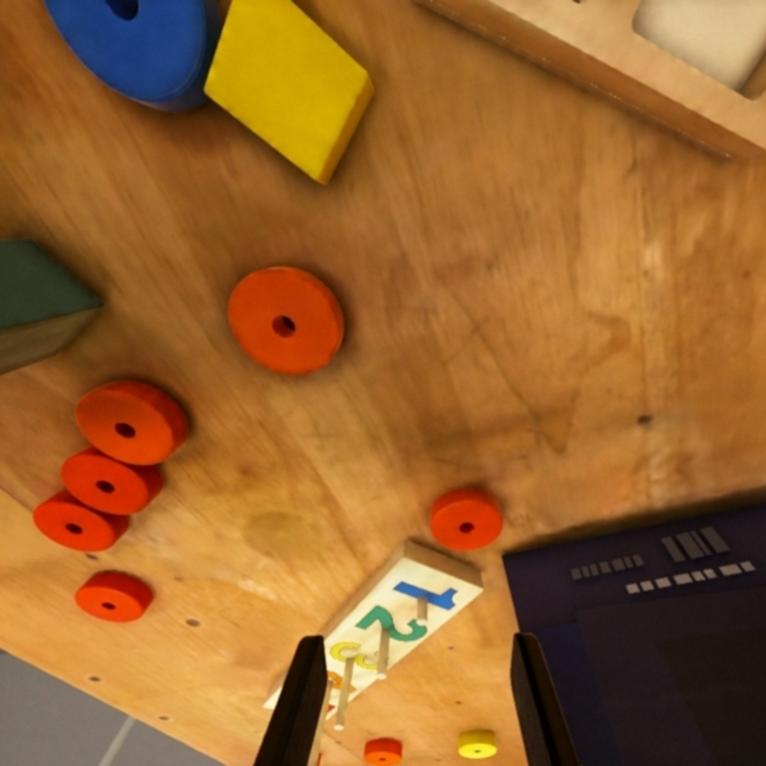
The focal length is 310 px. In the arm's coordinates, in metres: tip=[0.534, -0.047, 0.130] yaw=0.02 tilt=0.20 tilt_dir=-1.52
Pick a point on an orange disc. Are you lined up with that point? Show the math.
Orange disc: at (458, 527)
Going straight down, the gripper lands at: (420, 492)
Gap right in the image: about 0.020 m
Gap up in the image: about -0.013 m
Image right, in the arm's axes = (cos(yaw), sin(yaw)) = (cos(0.02), sin(0.02)) = (1.000, 0.020)
Image up, in the arm's axes = (-sin(yaw), cos(yaw)) = (-0.020, 1.000)
Move = gap right * image right + gap up * image up = 0.020 * (1.000, 0.020) + (-0.013) * (-0.020, 1.000) = (0.020, -0.013) m
Goal = tip + move = (0.534, -0.047) + (0.020, -0.013) = (0.554, -0.060) m
Length of the move = sqrt(0.020^2 + (-0.013)^2) = 0.024 m
Lined up (within 0.02 m)? 0.024 >= 0.02, so no
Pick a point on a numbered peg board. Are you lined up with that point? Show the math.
Numbered peg board: at (360, 637)
Going straight down, the gripper lands at: (420, 492)
Gap right in the image: about -0.037 m
Gap up in the image: about -0.113 m
Image right, in the arm's axes = (cos(yaw), sin(yaw)) = (cos(0.02), sin(0.02)) = (1.000, 0.020)
Image up, in the arm's axes = (-sin(yaw), cos(yaw)) = (-0.020, 1.000)
Move = gap right * image right + gap up * image up = -0.037 * (1.000, 0.020) + (-0.113) * (-0.020, 1.000) = (-0.035, -0.114) m
Goal = tip + move = (0.534, -0.047) + (-0.035, -0.114) = (0.499, -0.161) m
Length of the move = sqrt((-0.035)^2 + (-0.114)^2) = 0.119 m
Lined up (within 0.02 m)? 0.119 >= 0.02, so no
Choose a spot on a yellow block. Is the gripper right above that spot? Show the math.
Yellow block: at (281, 68)
Going straight down, the gripper lands at: (420, 492)
Gap right in the image: about -0.033 m
Gap up in the image: about 0.154 m
Image right, in the arm's axes = (cos(yaw), sin(yaw)) = (cos(0.02), sin(0.02)) = (1.000, 0.020)
Image up, in the arm's axes = (-sin(yaw), cos(yaw)) = (-0.020, 1.000)
Move = gap right * image right + gap up * image up = -0.033 * (1.000, 0.020) + 0.154 * (-0.020, 1.000) = (-0.036, 0.153) m
Goal = tip + move = (0.534, -0.047) + (-0.036, 0.153) = (0.498, 0.106) m
Length of the move = sqrt((-0.036)^2 + 0.153^2) = 0.157 m
Lined up (within 0.02 m)? 0.157 >= 0.02, so no
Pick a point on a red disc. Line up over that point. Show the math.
Red disc: at (88, 465)
Going straight down, the gripper lands at: (420, 492)
Gap right in the image: about -0.144 m
Gap up in the image: about 0.026 m
Image right, in the arm's axes = (cos(yaw), sin(yaw)) = (cos(0.02), sin(0.02)) = (1.000, 0.020)
Image up, in the arm's axes = (-sin(yaw), cos(yaw)) = (-0.020, 1.000)
Move = gap right * image right + gap up * image up = -0.144 * (1.000, 0.020) + 0.026 * (-0.020, 1.000) = (-0.145, 0.023) m
Goal = tip + move = (0.534, -0.047) + (-0.145, 0.023) = (0.389, -0.024) m
Length of the move = sqrt((-0.145)^2 + 0.023^2) = 0.147 m
Lined up before moving (within 0.02 m)? 0.147 >= 0.02, so no
